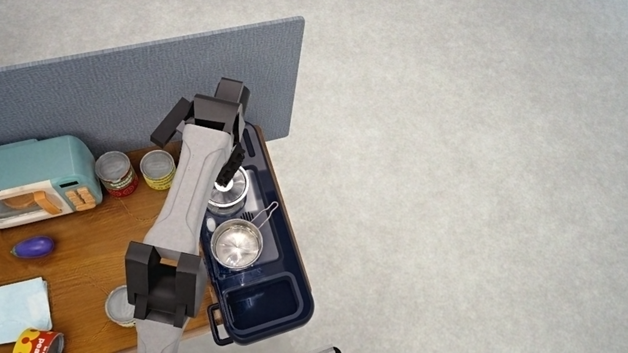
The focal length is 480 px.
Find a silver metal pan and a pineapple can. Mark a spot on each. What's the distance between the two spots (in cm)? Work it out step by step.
Silver metal pan: at (237, 251), depth ≈ 93.8 cm
Pineapple can: at (166, 182), depth ≈ 100.8 cm
Offset across the image ≈ 20.8 cm
Depth offset = 100.8 - 93.8 = 7.0 cm
Distance = √(offset across the image² + depth offset²) = √(20.8² + 7.0²) = 21.9 cm
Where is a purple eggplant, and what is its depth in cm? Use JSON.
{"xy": [42, 244], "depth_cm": 91.5}
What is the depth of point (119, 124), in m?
0.97
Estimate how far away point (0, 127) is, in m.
0.86
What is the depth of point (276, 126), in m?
1.19
